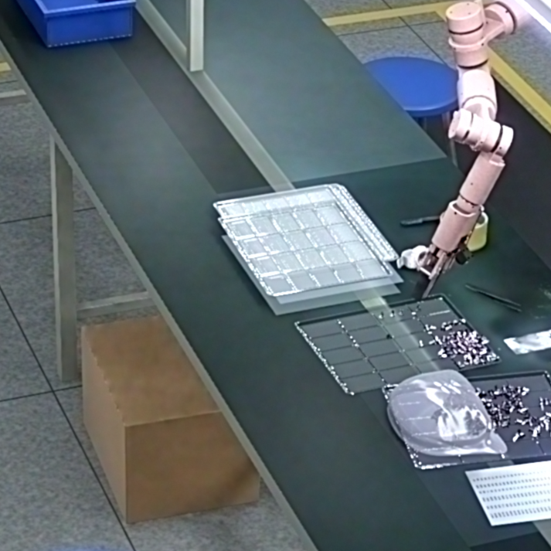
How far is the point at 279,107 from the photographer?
4900mm

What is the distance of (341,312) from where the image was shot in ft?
13.747

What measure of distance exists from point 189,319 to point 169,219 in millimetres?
372

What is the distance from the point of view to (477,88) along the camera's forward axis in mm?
4072

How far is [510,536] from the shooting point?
3.625 m

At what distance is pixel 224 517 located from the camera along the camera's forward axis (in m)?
4.897

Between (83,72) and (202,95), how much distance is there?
287mm

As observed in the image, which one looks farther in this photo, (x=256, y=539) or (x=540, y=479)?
(x=256, y=539)

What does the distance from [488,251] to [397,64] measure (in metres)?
1.478

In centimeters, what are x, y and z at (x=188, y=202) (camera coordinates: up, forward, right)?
(14.7, 453.3, -17.5)

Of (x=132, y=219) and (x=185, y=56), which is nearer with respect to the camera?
(x=132, y=219)

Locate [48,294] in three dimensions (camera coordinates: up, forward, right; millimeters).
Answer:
(-46, 5662, -568)

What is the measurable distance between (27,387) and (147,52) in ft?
2.762

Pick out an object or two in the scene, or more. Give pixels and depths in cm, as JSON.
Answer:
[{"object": "paper sheet", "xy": [535, 502], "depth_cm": 369.9}, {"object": "blue bin", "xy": [72, 5], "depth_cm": 531.2}, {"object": "translucent plastic bag", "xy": [416, 413], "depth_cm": 383.3}]

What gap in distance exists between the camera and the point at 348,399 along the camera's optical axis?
3946 millimetres

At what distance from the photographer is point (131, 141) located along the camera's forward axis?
4.747m

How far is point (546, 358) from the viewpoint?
4073 mm

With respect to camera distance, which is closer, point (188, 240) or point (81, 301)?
point (188, 240)
